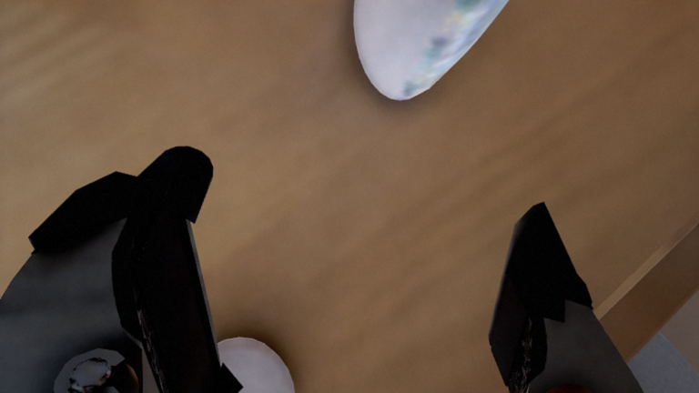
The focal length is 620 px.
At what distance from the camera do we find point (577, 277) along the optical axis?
11.0 cm

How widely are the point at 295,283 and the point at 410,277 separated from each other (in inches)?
1.67

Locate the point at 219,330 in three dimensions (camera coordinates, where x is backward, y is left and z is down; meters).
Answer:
(-0.212, 0.044, 0.046)

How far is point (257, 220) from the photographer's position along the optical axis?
22.1cm

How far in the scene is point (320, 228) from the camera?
225mm

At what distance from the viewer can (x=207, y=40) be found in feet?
0.751

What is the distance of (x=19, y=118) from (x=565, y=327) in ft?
0.625

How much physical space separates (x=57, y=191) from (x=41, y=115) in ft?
0.090

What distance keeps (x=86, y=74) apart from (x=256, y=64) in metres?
0.060

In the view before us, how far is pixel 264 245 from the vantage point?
0.721 feet

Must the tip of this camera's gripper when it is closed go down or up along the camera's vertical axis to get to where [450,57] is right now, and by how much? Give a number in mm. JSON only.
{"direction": "up", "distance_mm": 49}

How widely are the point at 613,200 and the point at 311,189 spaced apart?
4.84 inches

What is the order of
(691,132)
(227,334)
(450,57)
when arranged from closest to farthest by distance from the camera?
(450,57), (227,334), (691,132)

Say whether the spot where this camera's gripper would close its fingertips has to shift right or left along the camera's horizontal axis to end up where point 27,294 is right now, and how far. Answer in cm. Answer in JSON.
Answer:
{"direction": "left", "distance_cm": 4.6}

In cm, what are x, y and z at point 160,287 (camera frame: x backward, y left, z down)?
(-9.7, 3.0, 1.4)

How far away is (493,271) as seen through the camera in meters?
0.234

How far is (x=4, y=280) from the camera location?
0.661ft

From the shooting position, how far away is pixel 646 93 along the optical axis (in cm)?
26.2

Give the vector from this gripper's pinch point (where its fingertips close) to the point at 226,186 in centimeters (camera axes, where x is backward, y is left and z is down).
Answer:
(-8.6, 4.7, -1.0)

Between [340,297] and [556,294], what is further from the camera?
[340,297]

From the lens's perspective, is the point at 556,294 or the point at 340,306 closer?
the point at 556,294

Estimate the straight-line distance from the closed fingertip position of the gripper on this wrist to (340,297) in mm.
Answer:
93

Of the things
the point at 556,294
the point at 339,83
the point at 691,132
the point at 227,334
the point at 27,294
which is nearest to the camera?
the point at 27,294

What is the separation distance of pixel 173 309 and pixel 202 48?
0.147m

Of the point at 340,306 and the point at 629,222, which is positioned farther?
the point at 629,222

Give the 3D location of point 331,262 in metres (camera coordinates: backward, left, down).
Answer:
(-0.223, 0.006, 0.024)

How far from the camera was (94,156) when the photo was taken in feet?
0.701
